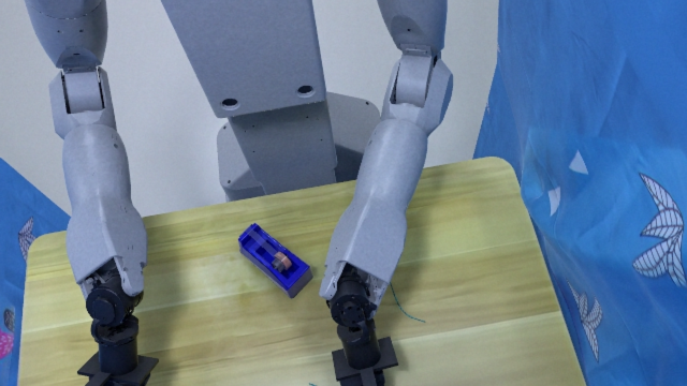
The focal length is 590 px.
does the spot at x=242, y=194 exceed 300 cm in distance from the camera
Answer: No
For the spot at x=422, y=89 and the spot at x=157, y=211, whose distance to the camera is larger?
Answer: The spot at x=157, y=211
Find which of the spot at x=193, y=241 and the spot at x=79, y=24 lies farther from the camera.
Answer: The spot at x=193, y=241
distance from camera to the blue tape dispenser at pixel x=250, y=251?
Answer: 110.2 cm
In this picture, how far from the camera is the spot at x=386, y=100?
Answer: 105.3 cm
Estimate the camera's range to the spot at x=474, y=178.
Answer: 119.1 cm
